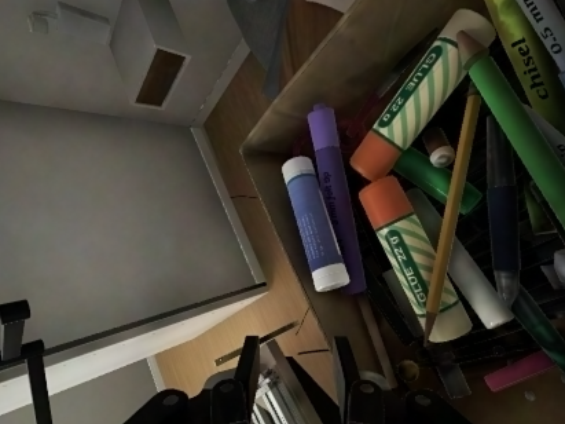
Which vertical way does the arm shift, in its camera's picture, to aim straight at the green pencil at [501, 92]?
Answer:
up
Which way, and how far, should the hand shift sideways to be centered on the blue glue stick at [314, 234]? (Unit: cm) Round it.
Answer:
right: 1 cm
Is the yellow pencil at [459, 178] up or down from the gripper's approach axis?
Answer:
up
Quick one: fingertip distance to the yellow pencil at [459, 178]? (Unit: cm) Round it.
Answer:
roughly 13 cm
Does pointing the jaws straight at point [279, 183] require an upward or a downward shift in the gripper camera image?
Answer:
up
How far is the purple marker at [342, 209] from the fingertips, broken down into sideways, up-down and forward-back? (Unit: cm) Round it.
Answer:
right: 3 cm, up: 7 cm, forward: 6 cm
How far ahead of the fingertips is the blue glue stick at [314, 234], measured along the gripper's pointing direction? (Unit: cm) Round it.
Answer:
roughly 5 cm
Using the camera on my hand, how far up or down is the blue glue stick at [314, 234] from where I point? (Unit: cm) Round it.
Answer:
up: 5 cm
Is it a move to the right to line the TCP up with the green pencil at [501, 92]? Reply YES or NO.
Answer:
YES
